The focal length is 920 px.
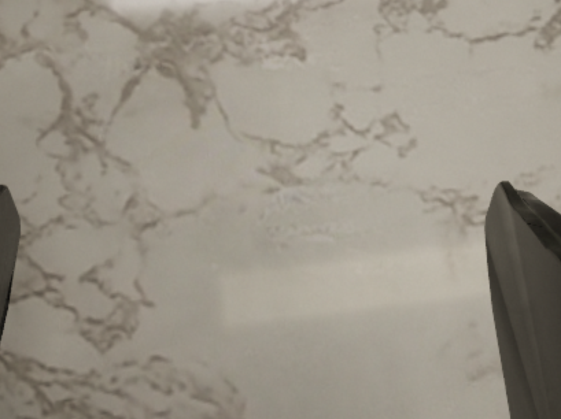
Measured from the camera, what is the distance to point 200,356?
0.22 meters

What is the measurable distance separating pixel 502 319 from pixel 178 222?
0.342ft

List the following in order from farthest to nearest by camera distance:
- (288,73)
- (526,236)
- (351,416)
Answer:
1. (288,73)
2. (351,416)
3. (526,236)

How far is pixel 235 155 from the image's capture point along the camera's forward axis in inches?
9.22

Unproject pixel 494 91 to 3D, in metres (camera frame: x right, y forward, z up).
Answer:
(0.057, 0.245, 0.032)

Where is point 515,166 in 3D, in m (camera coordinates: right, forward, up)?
(0.061, 0.240, 0.011)

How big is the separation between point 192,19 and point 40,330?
9.0cm

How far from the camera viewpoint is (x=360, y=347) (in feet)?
0.73

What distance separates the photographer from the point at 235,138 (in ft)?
0.77

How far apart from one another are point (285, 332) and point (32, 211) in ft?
0.23

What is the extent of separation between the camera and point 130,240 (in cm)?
22.6

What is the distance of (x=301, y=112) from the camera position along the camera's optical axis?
9.40 inches

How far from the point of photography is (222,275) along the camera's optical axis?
0.23 m

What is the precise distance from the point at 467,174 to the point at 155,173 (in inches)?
3.16

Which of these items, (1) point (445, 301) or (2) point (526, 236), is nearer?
(2) point (526, 236)

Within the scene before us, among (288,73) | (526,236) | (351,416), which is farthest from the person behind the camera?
(288,73)

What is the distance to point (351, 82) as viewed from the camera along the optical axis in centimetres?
24.2

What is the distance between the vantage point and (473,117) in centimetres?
24.3

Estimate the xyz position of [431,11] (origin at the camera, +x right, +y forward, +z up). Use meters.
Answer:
(0.041, 0.250, 0.054)

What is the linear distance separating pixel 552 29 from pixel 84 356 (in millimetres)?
152

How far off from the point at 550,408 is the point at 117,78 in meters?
0.15

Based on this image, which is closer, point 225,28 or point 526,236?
point 526,236
